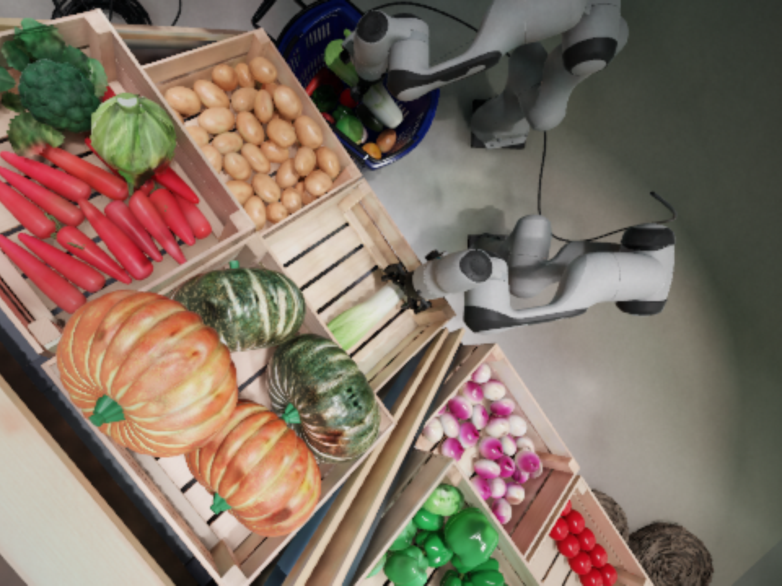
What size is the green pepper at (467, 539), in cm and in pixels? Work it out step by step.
Real size: about 8.4 cm
Edges: (453, 550), (490, 523)
Apparent size = sqrt((490 - 453)^2 + (550 - 523)^2) = 46 px
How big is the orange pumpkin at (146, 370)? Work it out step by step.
Real size: about 21.8 cm
Edges: (82, 306), (214, 437)
Apparent size = sqrt((214 - 82)^2 + (437 - 306)^2) = 186 px
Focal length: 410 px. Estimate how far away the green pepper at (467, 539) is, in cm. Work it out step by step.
Distance = focal length * real size / apparent size = 410 * 8.4 / 46 = 74.9 cm
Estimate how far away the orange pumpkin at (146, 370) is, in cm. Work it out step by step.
Distance = focal length * real size / apparent size = 410 * 21.8 / 186 = 48.1 cm
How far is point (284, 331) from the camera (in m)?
0.65
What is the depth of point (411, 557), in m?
0.77
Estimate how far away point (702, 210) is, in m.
1.67
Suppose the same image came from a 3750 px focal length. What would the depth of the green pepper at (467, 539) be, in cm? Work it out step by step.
Distance = focal length * real size / apparent size = 3750 * 8.4 / 46 = 684.8 cm
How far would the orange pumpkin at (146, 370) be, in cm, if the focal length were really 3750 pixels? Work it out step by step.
Distance = focal length * real size / apparent size = 3750 * 21.8 / 186 = 439.5 cm
